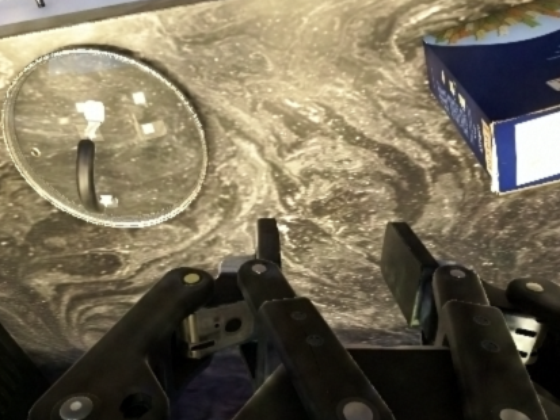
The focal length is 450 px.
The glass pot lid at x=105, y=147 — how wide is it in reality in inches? 6.5 inches
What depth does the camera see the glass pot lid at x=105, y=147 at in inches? 13.7 inches
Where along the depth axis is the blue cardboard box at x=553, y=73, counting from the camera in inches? 9.1 inches
